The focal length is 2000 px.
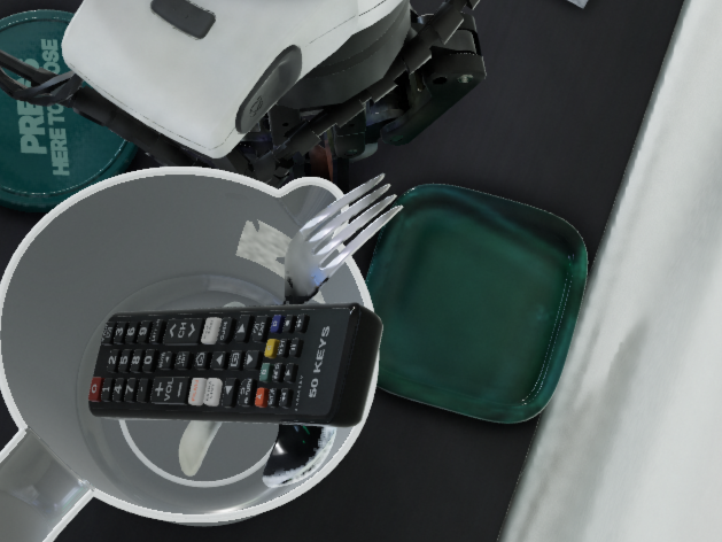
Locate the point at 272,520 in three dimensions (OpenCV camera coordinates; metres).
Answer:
(-0.036, 0.101, 0.809)

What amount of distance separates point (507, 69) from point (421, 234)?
0.083 meters

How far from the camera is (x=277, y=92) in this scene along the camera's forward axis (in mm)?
636

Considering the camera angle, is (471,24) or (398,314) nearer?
(471,24)

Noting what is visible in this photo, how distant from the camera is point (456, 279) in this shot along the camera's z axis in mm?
831

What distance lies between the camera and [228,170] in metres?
0.720

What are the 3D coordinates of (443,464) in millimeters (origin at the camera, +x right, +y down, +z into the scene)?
(34, 79, 816)

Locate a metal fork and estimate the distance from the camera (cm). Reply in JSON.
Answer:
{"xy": [300, 269], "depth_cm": 71.8}

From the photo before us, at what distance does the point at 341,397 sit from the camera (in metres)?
0.677

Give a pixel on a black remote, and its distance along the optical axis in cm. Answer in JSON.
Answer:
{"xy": [284, 356], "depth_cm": 70.5}

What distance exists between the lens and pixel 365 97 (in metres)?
0.720

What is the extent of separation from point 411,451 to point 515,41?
18.3 centimetres

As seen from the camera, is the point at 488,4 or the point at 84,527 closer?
the point at 84,527

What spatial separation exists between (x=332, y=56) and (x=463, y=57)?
9.1cm

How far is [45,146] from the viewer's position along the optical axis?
83.8cm

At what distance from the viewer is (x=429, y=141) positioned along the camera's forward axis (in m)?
0.849

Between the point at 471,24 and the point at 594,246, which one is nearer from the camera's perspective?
the point at 471,24

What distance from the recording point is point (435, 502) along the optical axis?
2.664ft

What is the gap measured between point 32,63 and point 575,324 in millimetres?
254
